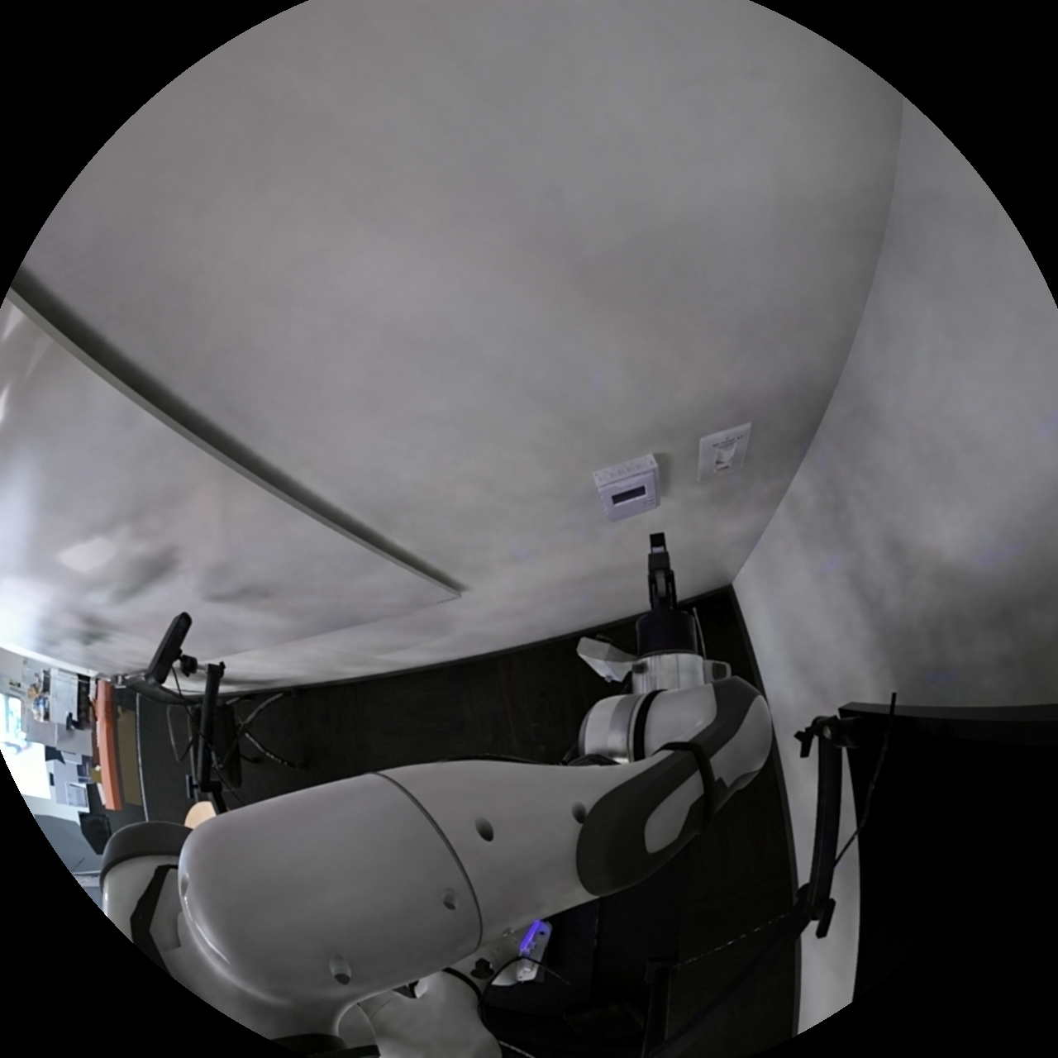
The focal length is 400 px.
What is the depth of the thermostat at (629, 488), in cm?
54.4
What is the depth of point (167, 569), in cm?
45.2
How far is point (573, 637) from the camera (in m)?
1.537
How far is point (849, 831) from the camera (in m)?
0.488
